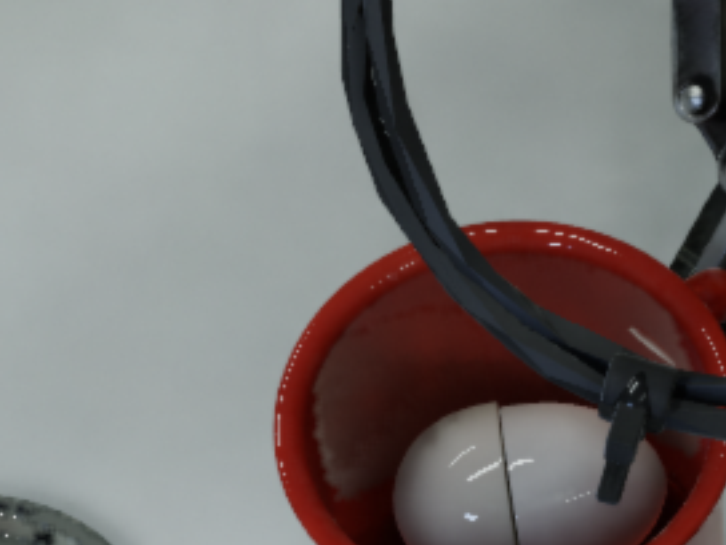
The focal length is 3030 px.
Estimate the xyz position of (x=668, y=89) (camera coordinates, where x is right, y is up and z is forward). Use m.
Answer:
(0.079, 0.047, 0.780)

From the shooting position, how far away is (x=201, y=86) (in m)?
0.795

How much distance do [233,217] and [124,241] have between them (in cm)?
2.8

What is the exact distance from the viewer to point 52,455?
2.396 feet

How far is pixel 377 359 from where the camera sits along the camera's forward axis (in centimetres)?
62.7

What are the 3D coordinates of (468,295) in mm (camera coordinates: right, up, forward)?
(17, -4, 492)

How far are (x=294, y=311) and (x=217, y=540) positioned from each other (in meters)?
0.067

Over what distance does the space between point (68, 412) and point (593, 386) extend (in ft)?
0.903

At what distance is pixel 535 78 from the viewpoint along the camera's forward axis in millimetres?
786

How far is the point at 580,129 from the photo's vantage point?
775 mm

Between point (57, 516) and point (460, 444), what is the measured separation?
0.123 m

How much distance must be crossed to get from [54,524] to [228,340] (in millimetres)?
66

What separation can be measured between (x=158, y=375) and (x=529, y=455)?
0.460ft

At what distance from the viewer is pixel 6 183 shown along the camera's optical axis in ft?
2.565

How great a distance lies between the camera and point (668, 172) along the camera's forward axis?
76.4cm

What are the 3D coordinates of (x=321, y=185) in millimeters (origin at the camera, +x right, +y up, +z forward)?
(-10, 22, 772)

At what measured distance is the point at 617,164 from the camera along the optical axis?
767 millimetres

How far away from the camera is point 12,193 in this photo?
30.69 inches
